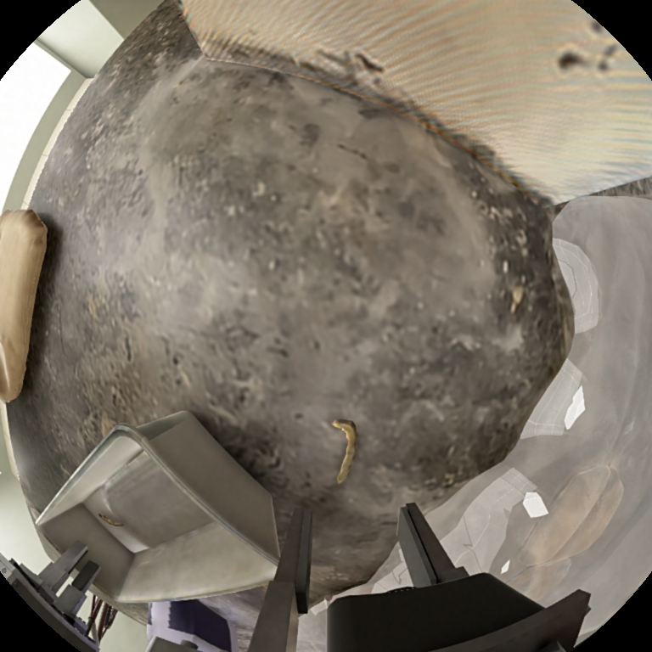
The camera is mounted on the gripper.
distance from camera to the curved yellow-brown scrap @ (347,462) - 0.18 metres
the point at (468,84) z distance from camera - 0.10 metres
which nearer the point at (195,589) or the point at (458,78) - The point at (458,78)
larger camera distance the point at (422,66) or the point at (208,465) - The point at (208,465)
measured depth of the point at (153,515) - 0.20 metres
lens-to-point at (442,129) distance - 0.15 metres
